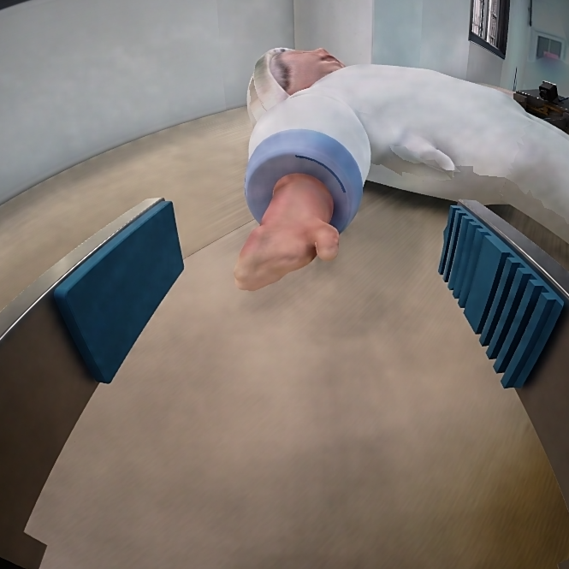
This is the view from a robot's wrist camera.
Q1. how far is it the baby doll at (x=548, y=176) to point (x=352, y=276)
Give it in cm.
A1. 13.6 centimetres

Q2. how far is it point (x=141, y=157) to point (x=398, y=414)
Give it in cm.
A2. 43.2 centimetres

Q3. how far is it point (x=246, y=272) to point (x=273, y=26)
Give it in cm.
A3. 69.1 centimetres

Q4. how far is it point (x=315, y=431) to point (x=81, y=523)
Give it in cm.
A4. 10.5 centimetres

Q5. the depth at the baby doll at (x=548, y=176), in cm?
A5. 13.2 centimetres

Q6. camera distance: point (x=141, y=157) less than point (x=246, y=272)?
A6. no

